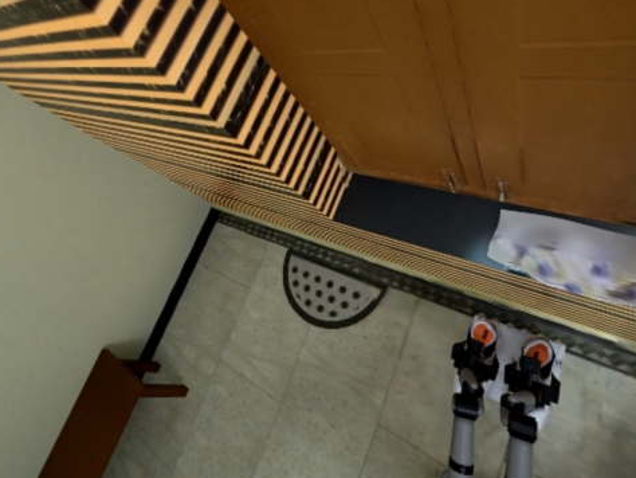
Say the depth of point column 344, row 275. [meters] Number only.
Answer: 2.15
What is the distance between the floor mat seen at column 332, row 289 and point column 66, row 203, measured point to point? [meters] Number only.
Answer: 1.46
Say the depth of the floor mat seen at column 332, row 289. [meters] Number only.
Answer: 2.15
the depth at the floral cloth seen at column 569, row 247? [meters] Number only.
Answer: 1.15
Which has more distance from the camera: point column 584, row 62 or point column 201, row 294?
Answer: point column 201, row 294
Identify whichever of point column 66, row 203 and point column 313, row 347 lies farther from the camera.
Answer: point column 313, row 347
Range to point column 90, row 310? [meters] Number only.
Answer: 2.03
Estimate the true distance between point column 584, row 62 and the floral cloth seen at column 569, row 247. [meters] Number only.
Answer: 0.65
